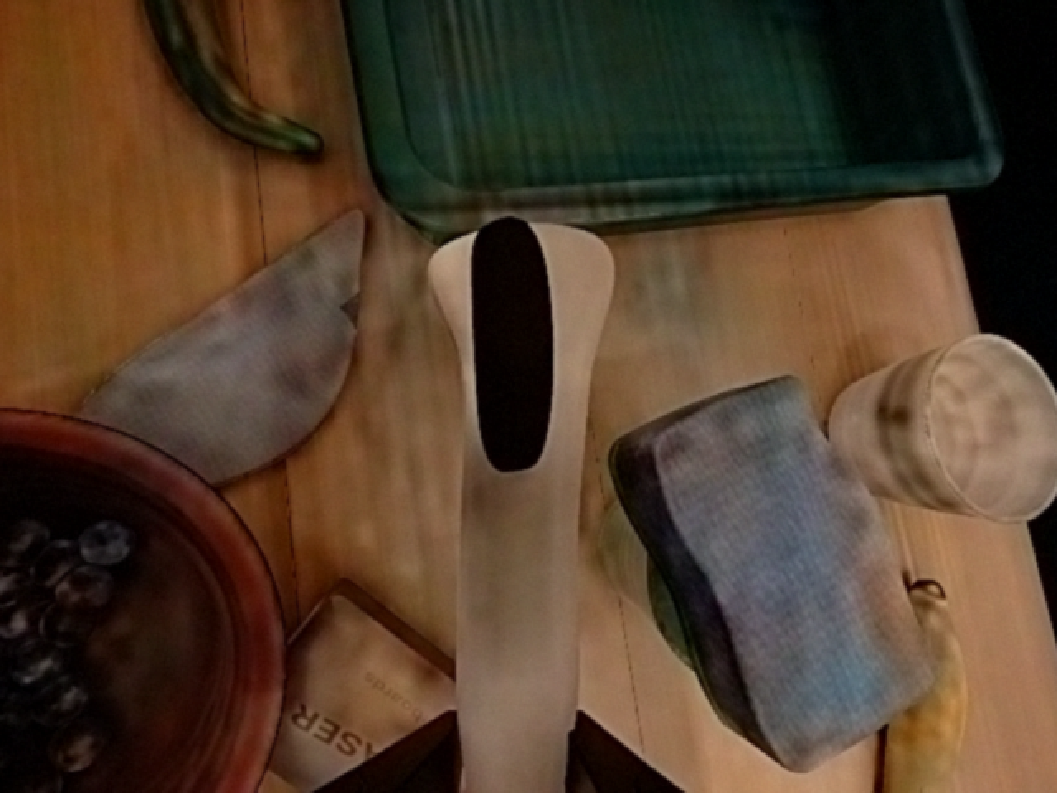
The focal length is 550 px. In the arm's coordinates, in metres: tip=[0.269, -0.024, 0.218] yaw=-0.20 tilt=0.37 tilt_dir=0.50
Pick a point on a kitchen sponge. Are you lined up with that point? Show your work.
Kitchen sponge: at (778, 534)
Where the gripper would land: (448, 598)
Error right in the picture ≈ 0.089 m
Error up in the picture ≈ 0.037 m
Picture right, in the arm's axes = (cos(yaw), sin(yaw)) = (cos(-0.20), sin(-0.20)) = (0.980, -0.199)
Picture up, in the arm's axes = (-sin(yaw), cos(yaw)) = (0.199, 0.980)
Move = error right × picture right + error up × picture up = 0.089 × (0.980, -0.199) + 0.037 × (0.199, 0.980) = (0.095, 0.019) m
Goal = tip + move = (0.269, -0.024) + (0.095, 0.019) = (0.364, -0.005) m
Distance to move = √(0.095² + 0.019²) = 0.097 m
Lined up (within 0.02 m)? 0.097 ≥ 0.02, so no
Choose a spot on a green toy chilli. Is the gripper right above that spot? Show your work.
Green toy chilli: at (202, 71)
Where the gripper would land: (448, 598)
Error right in the picture ≈ -0.116 m
Error up in the picture ≈ 0.229 m
Picture right, in the arm's axes = (cos(yaw), sin(yaw)) = (cos(-0.20), sin(-0.20)) = (0.980, -0.199)
Picture up, in the arm's axes = (-sin(yaw), cos(yaw)) = (0.199, 0.980)
Move = error right × picture right + error up × picture up = -0.116 × (0.980, -0.199) + 0.229 × (0.199, 0.980) = (-0.068, 0.248) m
Goal = tip + move = (0.269, -0.024) + (-0.068, 0.248) = (0.201, 0.224) m
Distance to move = √((-0.068)² + 0.248²) = 0.257 m
Lined up (within 0.02 m)? 0.257 ≥ 0.02, so no
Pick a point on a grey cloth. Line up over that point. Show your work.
Grey cloth: at (261, 387)
Where the gripper would land: (448, 598)
Error right in the picture ≈ -0.084 m
Error up in the picture ≈ 0.094 m
Picture right, in the arm's axes = (cos(yaw), sin(yaw)) = (cos(-0.20), sin(-0.20)) = (0.980, -0.199)
Picture up, in the arm's axes = (-sin(yaw), cos(yaw)) = (0.199, 0.980)
Move = error right × picture right + error up × picture up = -0.084 × (0.980, -0.199) + 0.094 × (0.199, 0.980) = (-0.064, 0.109) m
Goal = tip + move = (0.269, -0.024) + (-0.064, 0.109) = (0.205, 0.085) m
Distance to move = √((-0.064)² + 0.109²) = 0.126 m
Lined up to begin with (within 0.02 m)? 0.126 ≥ 0.02, so no
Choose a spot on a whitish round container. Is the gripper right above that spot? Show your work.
Whitish round container: at (943, 436)
Where the gripper would land: (448, 598)
Error right in the picture ≈ 0.297 m
Error up in the picture ≈ 0.083 m
Picture right, in the arm's axes = (cos(yaw), sin(yaw)) = (cos(-0.20), sin(-0.20)) = (0.980, -0.199)
Picture up, in the arm's axes = (-sin(yaw), cos(yaw)) = (0.199, 0.980)
Move = error right × picture right + error up × picture up = 0.297 × (0.980, -0.199) + 0.083 × (0.199, 0.980) = (0.308, 0.022) m
Goal = tip + move = (0.269, -0.024) + (0.308, 0.022) = (0.577, -0.002) m
Distance to move = √(0.308² + 0.022²) = 0.309 m
Lined up (within 0.02 m)? 0.309 ≥ 0.02, so no
